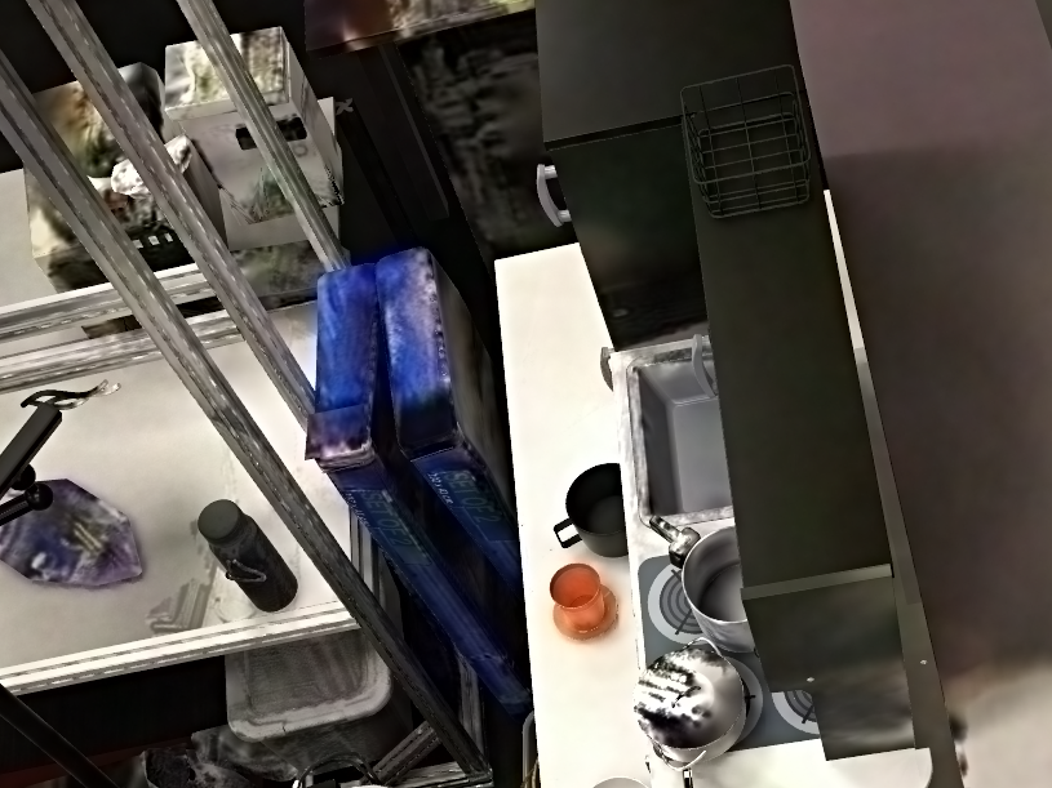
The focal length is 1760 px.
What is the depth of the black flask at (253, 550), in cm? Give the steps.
Physical size: about 8.3 cm
Opposite edges: (226, 571), (268, 539)
Apparent size = sqrt((268 - 226)^2 + (571 - 539)^2) = 53 px
Depth = focal length * physical size / apparent size = 1760 * 8.3 / 53 = 275.6 cm
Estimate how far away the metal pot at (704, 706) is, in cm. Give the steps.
Physical size: about 12.1 cm
Opposite edges: (632, 699), (743, 699)
Apparent size = 743 - 632 = 111 px
Depth = focal length * physical size / apparent size = 1760 * 12.1 / 111 = 191.9 cm
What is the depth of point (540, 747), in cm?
254.2
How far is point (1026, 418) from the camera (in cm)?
210.9
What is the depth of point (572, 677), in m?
2.590
